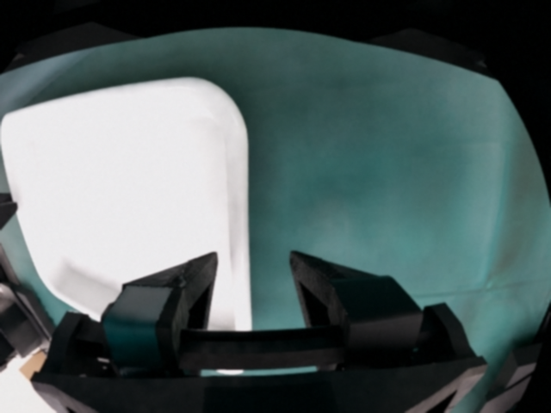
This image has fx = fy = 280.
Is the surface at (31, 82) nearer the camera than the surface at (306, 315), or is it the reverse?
surface at (306, 315)

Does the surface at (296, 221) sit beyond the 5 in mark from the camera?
yes

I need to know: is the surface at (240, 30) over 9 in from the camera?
no

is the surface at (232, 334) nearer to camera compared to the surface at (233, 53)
yes

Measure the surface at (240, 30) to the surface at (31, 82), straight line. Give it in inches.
8.1

